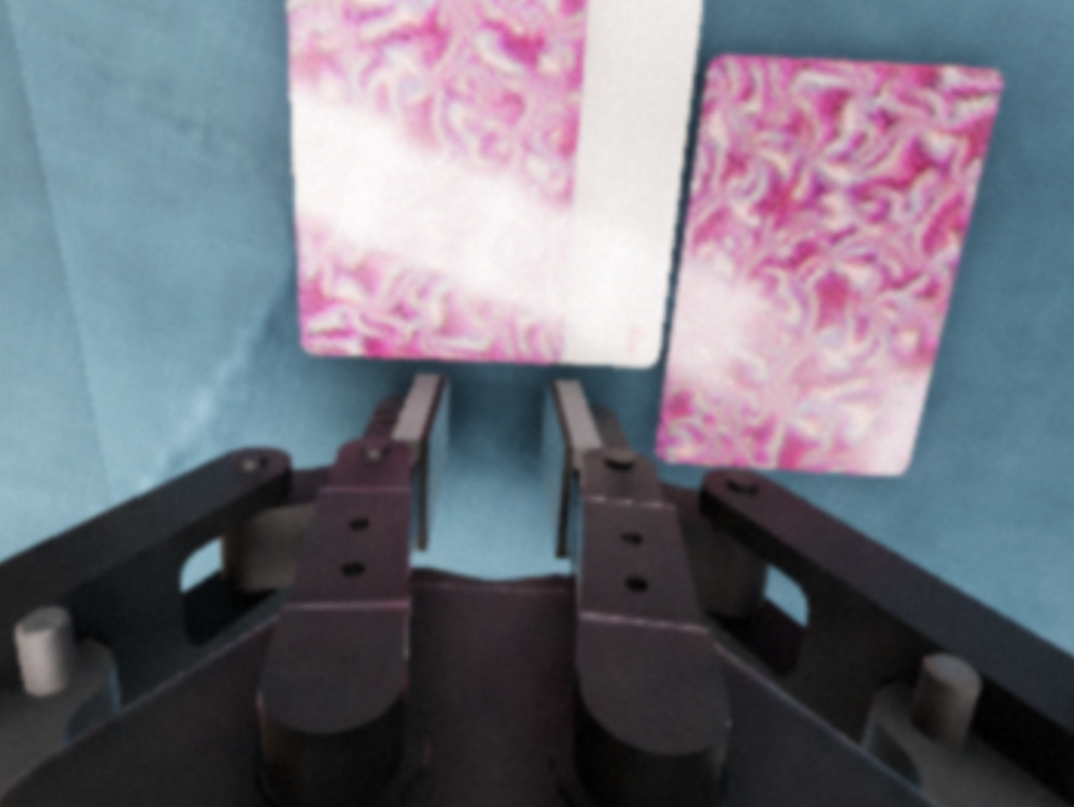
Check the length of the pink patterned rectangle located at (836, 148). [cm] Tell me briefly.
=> A ruler laid along the pink patterned rectangle located at (836, 148) would read about 8.6 cm.
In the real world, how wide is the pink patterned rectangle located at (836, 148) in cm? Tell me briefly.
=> In reality, the pink patterned rectangle located at (836, 148) is 5.6 cm wide.
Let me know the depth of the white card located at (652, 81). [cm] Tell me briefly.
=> The camera is separated from the white card located at (652, 81) by 13.8 cm.
